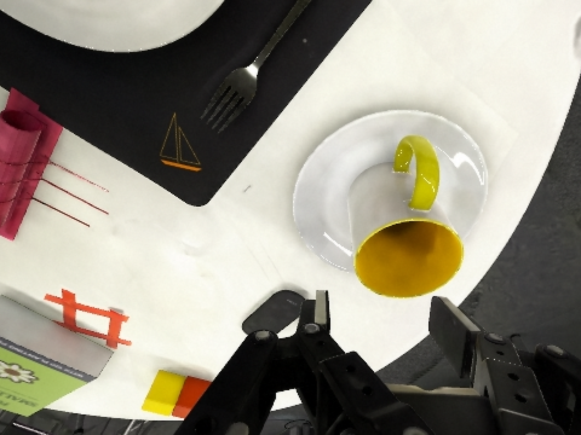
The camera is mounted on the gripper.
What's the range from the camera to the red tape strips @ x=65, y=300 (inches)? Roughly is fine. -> 18
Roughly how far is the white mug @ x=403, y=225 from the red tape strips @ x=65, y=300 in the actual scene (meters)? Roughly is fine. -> 0.48
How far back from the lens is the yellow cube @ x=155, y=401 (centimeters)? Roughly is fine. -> 50
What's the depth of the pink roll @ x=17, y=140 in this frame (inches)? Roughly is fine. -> 11
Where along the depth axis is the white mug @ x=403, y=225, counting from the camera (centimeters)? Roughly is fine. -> 30
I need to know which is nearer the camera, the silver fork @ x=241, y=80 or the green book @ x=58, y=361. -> silver fork
